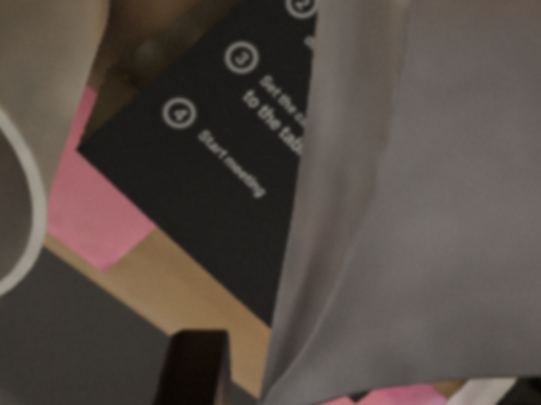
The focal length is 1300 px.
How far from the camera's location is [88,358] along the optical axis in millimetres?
2105

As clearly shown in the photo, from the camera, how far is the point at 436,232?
0.642ft

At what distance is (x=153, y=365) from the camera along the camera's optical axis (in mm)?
2084

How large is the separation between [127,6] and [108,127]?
0.058 m

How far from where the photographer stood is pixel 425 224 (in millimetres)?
199

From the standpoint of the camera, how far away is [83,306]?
2032mm

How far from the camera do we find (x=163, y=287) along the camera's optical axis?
0.567 m

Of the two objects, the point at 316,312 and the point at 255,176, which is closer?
the point at 316,312

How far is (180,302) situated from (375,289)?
38.4 centimetres

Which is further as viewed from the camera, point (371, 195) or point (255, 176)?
point (255, 176)

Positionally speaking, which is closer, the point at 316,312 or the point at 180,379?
the point at 180,379

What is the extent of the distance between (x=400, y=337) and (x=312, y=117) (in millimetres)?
64

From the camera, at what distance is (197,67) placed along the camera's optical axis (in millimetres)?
440

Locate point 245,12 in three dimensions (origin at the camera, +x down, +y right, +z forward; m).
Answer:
(-0.062, -0.008, 0.433)

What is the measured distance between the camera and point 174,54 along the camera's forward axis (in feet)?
1.605

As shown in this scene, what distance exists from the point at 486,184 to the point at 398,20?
7.1cm

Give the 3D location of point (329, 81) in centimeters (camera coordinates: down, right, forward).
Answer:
(-1.9, 0.9, 20.9)
